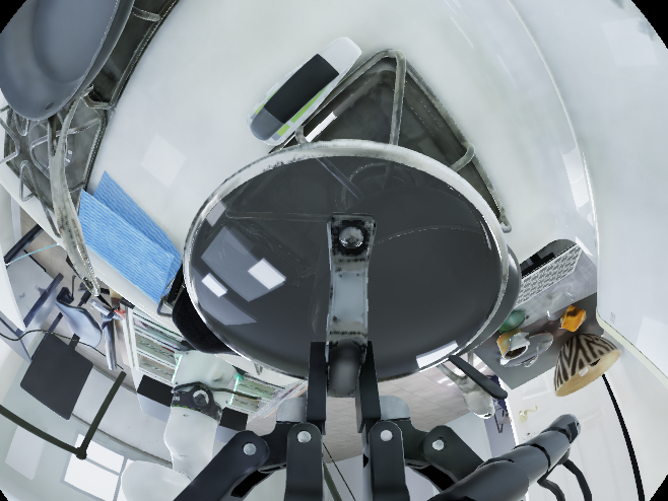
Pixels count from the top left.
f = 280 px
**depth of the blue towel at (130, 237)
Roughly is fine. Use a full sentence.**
By my estimate, the blue towel at (130, 237) is 29 centimeters from the camera.

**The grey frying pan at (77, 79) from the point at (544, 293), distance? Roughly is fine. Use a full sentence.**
From the grey frying pan at (77, 79) to the point at (544, 293) it is 94 centimeters.

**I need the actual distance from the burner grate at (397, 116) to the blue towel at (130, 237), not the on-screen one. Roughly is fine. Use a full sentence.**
The estimated distance from the blue towel at (130, 237) to the burner grate at (397, 116) is 33 centimeters.

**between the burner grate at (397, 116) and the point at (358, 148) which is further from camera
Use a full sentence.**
Measured from the camera, the farther of the burner grate at (397, 116) and the point at (358, 148) is the burner grate at (397, 116).

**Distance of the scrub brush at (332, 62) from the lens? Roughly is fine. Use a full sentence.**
The camera depth at the scrub brush at (332, 62) is 14 centimeters.

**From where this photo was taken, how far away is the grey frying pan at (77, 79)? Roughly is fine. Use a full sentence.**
The grey frying pan at (77, 79) lies at roughly 14 centimeters from the camera.

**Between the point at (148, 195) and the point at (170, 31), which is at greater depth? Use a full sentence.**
Given the point at (148, 195) and the point at (170, 31), the farther one from the lens is the point at (148, 195).

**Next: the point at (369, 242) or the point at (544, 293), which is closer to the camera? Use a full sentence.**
The nearer to the camera, of the point at (369, 242) and the point at (544, 293), is the point at (369, 242).

